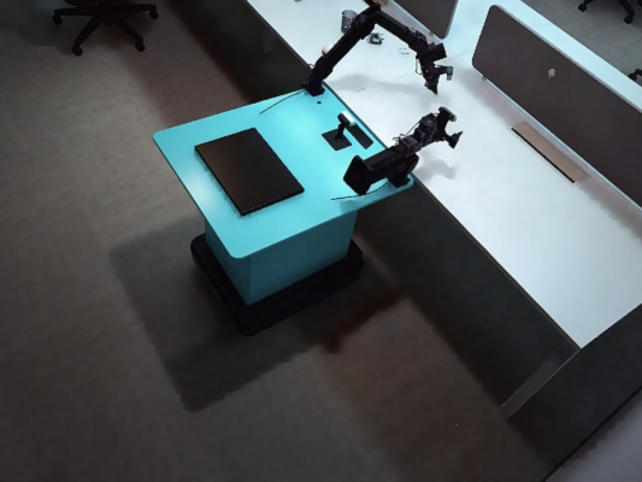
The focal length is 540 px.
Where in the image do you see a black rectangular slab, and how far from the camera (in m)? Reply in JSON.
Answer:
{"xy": [261, 169], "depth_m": 2.048}

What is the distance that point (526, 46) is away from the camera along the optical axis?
2.27 m

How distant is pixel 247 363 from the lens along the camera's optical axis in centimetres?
242.9

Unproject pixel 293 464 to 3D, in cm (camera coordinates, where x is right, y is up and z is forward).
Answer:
(-11.0, -89.5, 218.8)

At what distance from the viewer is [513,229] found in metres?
2.02

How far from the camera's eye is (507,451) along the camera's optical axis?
2.28 metres

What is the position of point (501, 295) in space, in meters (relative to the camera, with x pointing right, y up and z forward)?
(0.922, -0.280, 2.745)

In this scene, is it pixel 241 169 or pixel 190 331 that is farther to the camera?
pixel 190 331

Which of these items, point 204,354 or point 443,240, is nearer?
point 204,354

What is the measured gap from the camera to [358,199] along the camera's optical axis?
204.3 cm

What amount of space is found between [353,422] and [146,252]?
130.3cm

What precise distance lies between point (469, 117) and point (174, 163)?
1.28 metres

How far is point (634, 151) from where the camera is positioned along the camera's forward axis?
2.04 metres

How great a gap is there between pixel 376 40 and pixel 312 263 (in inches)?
45.04

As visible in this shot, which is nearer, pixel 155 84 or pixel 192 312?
pixel 192 312

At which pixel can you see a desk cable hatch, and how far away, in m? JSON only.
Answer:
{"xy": [540, 141], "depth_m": 2.333}

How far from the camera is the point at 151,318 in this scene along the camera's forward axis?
2524mm

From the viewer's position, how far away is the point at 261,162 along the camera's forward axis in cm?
207.1

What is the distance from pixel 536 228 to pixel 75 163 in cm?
242.0
